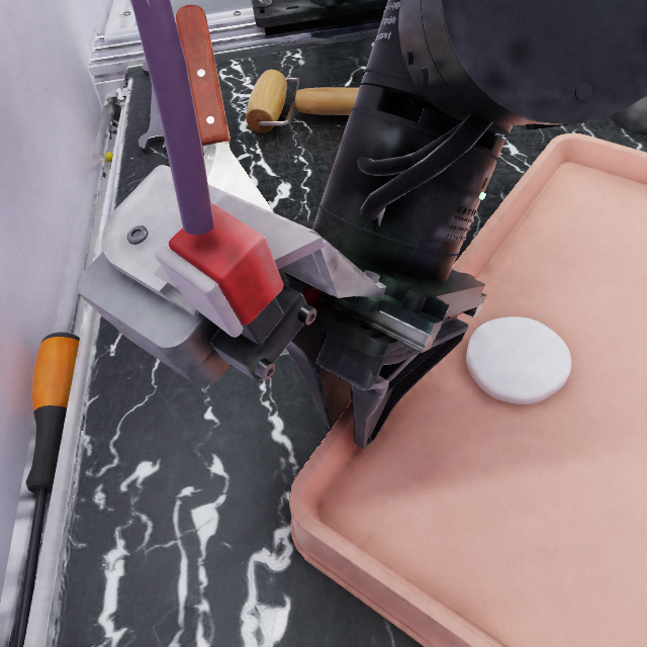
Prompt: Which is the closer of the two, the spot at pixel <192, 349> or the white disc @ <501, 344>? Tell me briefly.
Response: Looks like the spot at pixel <192, 349>.

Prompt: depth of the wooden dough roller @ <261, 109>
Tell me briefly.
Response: 49.6 centimetres.

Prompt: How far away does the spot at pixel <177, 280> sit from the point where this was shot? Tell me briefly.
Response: Around 11.9 centimetres.

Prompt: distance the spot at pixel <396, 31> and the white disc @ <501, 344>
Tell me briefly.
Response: Around 18.4 centimetres, point to point.

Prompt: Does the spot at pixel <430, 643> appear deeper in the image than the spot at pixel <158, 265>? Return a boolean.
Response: true

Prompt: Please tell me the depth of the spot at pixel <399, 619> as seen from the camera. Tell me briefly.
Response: It's 25.1 centimetres away.

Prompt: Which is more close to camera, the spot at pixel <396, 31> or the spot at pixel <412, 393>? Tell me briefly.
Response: It's the spot at pixel <396, 31>.

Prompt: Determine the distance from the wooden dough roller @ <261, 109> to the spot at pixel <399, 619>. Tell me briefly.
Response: It's about 41.4 centimetres.

